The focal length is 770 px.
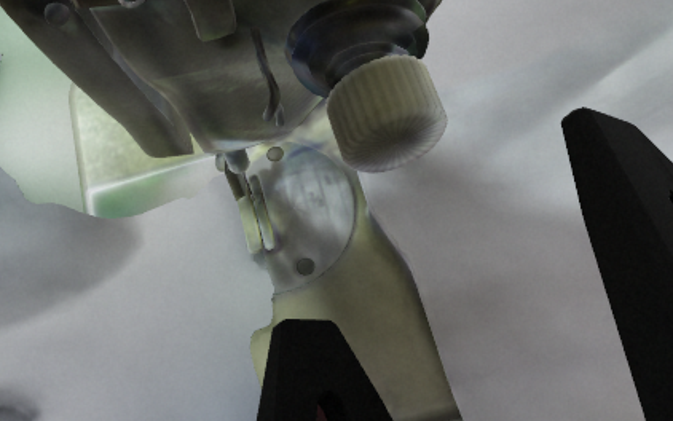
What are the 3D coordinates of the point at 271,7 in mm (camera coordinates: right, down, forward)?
(-12, -38, 147)

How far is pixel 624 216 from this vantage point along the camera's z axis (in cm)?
8.9

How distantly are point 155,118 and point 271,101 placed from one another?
1.76 inches

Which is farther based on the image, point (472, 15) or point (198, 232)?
point (472, 15)

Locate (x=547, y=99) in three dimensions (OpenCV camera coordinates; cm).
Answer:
(7.4, -3.9, 28.0)

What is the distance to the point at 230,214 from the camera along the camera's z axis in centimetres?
27.8

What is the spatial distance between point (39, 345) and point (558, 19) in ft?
0.719

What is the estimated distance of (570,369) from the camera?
243 millimetres

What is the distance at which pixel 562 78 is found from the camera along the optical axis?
0.929ft

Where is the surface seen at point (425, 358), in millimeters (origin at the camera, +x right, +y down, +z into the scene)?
(29, 48, 251)

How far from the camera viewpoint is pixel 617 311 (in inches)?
3.29

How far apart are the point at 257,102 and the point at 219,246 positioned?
0.312ft

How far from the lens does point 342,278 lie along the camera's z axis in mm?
266

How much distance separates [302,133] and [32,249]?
0.108 m

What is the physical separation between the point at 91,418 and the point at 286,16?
156 millimetres

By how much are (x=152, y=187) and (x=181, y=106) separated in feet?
0.369

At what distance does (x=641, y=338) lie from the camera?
0.080 metres

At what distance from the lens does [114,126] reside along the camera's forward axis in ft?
0.992

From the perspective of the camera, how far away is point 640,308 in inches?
3.21
